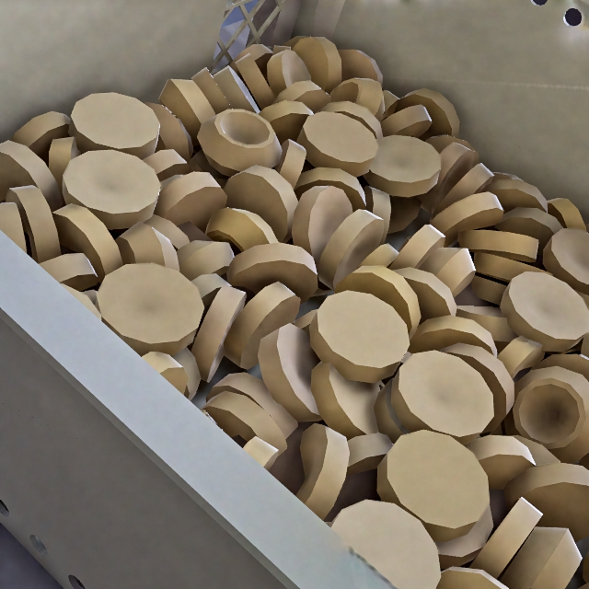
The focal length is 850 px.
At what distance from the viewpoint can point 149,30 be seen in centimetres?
38.8

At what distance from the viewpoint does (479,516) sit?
0.279 metres

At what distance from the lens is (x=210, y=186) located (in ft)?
1.159

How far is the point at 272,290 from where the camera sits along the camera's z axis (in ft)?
1.099

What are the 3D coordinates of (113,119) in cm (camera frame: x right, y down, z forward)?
(-7.7, -7.5, 36.2)

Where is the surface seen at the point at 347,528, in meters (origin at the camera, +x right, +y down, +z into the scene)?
(0.016, 0.072, 0.263)

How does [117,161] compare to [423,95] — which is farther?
[423,95]

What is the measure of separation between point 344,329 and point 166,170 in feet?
0.347

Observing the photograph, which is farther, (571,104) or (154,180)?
(571,104)

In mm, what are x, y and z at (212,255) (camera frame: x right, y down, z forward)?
(-33, -16, 341)

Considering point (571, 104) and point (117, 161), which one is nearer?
point (117, 161)

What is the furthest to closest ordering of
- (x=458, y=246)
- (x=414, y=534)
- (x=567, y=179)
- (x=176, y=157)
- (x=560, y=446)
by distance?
(x=567, y=179) > (x=458, y=246) > (x=176, y=157) > (x=560, y=446) > (x=414, y=534)

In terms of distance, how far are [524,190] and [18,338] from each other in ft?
0.901

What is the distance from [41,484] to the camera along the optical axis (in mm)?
252

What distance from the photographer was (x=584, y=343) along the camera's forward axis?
361 millimetres

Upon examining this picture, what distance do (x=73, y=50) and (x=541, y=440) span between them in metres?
0.248

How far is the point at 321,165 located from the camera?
390 millimetres

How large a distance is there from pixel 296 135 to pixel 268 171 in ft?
0.176

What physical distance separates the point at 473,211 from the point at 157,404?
9.83 inches

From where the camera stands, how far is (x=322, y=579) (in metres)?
0.165

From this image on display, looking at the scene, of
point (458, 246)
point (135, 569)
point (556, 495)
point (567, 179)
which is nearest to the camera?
point (135, 569)

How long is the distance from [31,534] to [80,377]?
0.395 ft

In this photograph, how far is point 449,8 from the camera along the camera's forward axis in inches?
16.97
